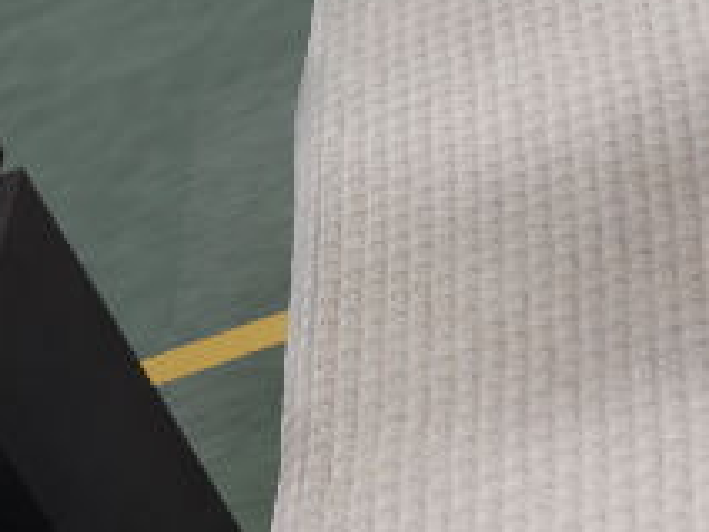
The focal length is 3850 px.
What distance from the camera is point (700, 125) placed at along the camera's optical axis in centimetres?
122.4

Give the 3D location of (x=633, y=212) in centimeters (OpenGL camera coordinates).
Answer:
(8.7, 1.7, -119.9)

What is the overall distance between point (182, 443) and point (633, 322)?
37.5 cm

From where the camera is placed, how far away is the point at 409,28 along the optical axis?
1.36 m

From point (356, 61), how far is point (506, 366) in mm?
232

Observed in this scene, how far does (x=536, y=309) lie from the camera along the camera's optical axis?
117.6cm

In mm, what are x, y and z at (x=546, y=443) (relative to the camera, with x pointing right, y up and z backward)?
(56, -51, -1114)

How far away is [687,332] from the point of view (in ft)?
3.71

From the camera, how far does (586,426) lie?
111.3 cm

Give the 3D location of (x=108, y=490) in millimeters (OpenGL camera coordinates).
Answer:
(-89, -81, -1403)

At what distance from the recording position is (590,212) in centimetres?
120.9

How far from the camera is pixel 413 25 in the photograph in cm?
136.4

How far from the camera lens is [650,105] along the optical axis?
49.10 inches

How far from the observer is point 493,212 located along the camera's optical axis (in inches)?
48.55
